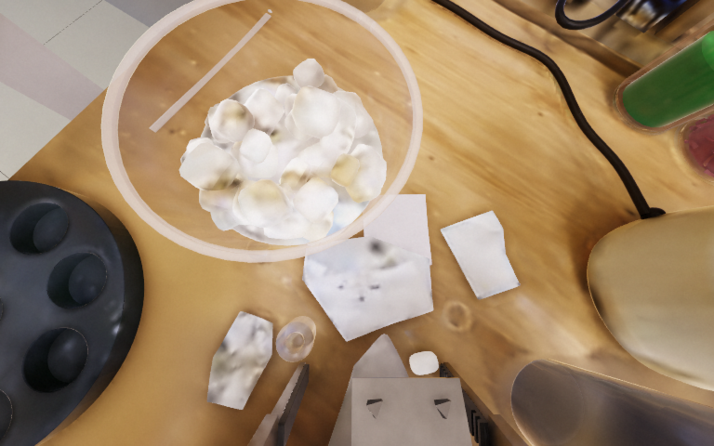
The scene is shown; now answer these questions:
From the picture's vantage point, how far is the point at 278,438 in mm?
104

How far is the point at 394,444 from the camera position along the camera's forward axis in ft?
0.165

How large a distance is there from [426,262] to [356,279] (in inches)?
2.17

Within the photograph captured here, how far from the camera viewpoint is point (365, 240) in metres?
0.179

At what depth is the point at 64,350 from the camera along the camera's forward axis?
6.08 inches

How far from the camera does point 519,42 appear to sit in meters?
0.228

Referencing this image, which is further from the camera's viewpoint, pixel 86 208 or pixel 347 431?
pixel 86 208

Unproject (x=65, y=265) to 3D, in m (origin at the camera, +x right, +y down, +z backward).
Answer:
(-0.207, 0.030, -0.159)

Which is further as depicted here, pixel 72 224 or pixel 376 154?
pixel 72 224

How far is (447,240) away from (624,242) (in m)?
0.125

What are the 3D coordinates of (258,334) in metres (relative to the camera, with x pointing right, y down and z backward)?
(-0.069, 0.078, -0.158)

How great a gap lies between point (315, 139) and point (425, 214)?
123 mm

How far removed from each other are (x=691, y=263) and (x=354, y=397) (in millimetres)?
212

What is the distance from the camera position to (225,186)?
81mm

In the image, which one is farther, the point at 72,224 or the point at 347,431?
the point at 72,224

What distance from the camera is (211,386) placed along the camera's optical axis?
0.151m

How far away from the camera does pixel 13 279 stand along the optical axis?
151 millimetres
